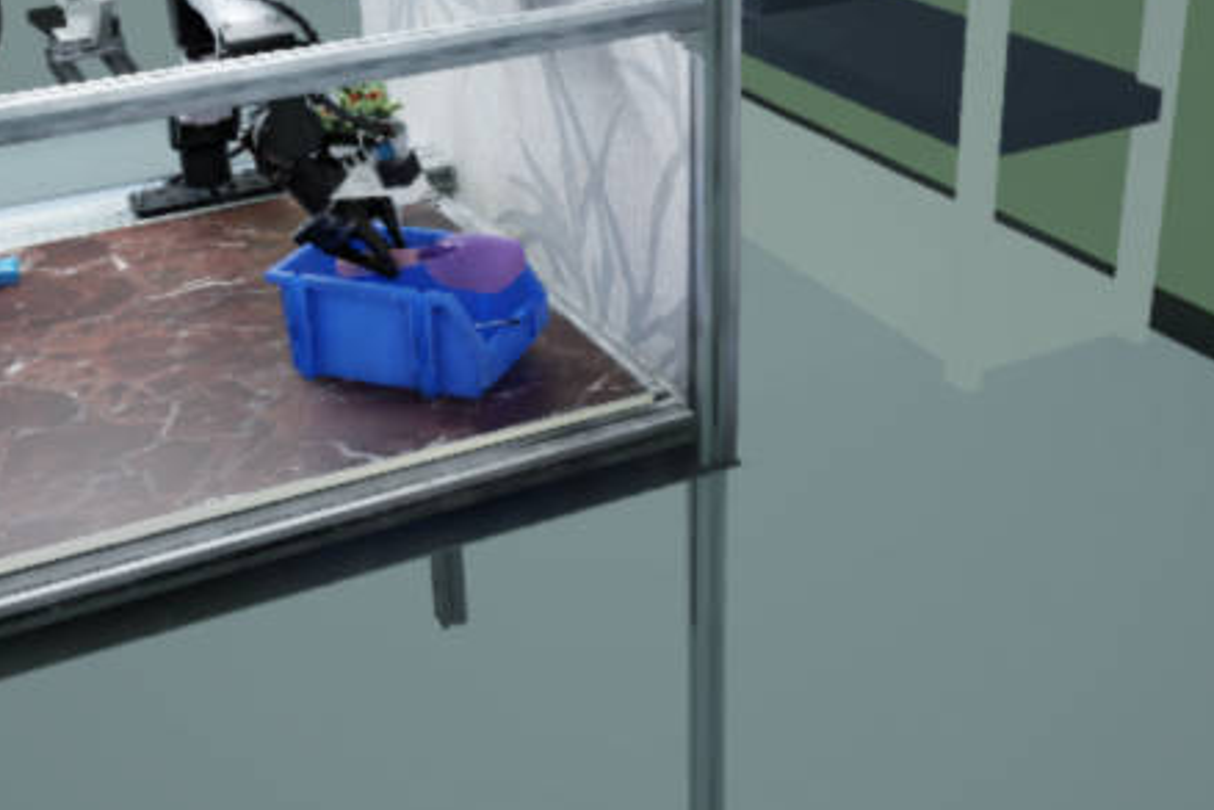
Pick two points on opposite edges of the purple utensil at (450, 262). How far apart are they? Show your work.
Real size ~ 13.3 cm
Edge pixels: (396, 262), (524, 262)
Size in the image = 524 - 396 = 128 px
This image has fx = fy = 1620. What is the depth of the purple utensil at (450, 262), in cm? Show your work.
Depth = focal length * real size / size in the image = 1620 * 13.3 / 128 = 168.3 cm
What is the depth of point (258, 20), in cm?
159.1
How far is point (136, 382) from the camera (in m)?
1.627
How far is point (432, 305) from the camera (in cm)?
153.6
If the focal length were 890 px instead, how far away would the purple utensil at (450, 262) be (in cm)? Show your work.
Depth = focal length * real size / size in the image = 890 * 13.3 / 128 = 92.5 cm
